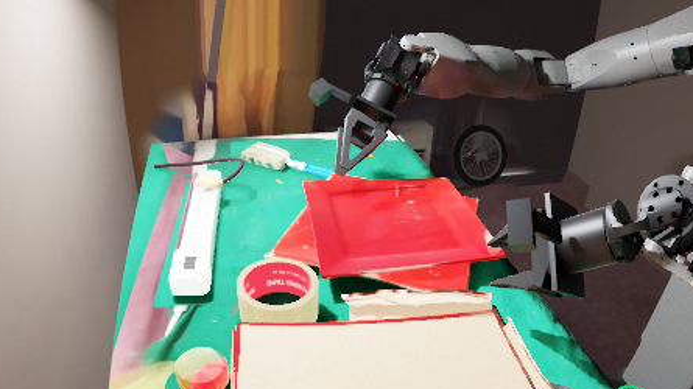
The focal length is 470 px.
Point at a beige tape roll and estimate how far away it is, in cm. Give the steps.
Pixel: (296, 283)
Edges: (236, 290), (317, 290)
Size in pixels = 317 - 236 = 81 px
Physical size ≈ 8.8 cm
Distance = focal length * physical size / size in pixels = 470 * 8.8 / 81 = 51.1 cm
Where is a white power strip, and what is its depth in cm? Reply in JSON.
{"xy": [193, 269], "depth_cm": 54.5}
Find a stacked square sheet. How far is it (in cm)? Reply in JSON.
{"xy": [237, 361], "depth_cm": 36.2}
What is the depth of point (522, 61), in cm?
89.5
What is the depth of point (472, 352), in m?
0.383
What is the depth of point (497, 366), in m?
0.367
